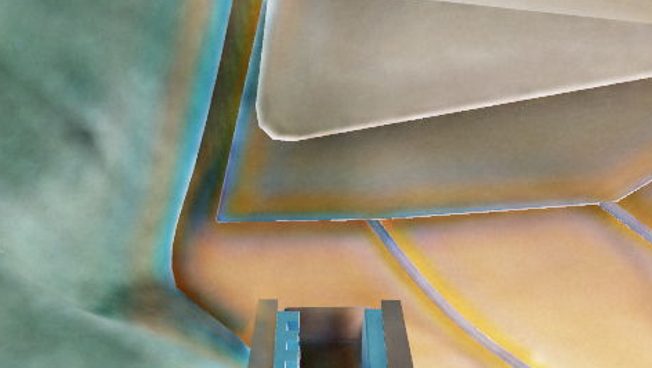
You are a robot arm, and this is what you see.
Of point (268,190) and point (398,354), the more remote from the camera is point (268,190).
Out of point (602,29) and point (37,353), closest to the camera is point (602,29).
A straight line from point (602,29) to point (268,190) would be 2.8 in long.
The distance from the camera to point (167,262) is 5.1 in.
In the real scene, point (398,354) and point (149,132) are separated by 2.3 in, point to point.
